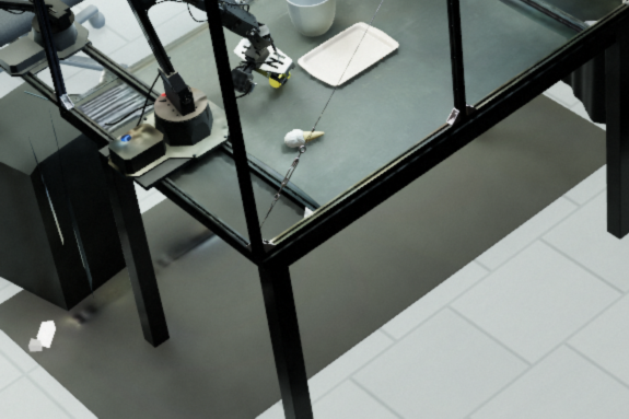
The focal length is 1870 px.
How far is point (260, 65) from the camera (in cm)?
432.5
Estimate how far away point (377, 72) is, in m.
4.457
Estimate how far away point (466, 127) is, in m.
4.287
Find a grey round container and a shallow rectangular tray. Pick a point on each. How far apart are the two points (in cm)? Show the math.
Grey round container: at (307, 7), depth ≈ 449.5 cm
Shallow rectangular tray: at (324, 56), depth ≈ 452.0 cm
Difference across the image ≈ 12.3 cm
Depth difference = 452.0 - 449.5 = 2.5 cm
Distance = sqrt(difference across the image^2 + depth difference^2) = sqrt(12.3^2 + 2.5^2) = 12.6 cm
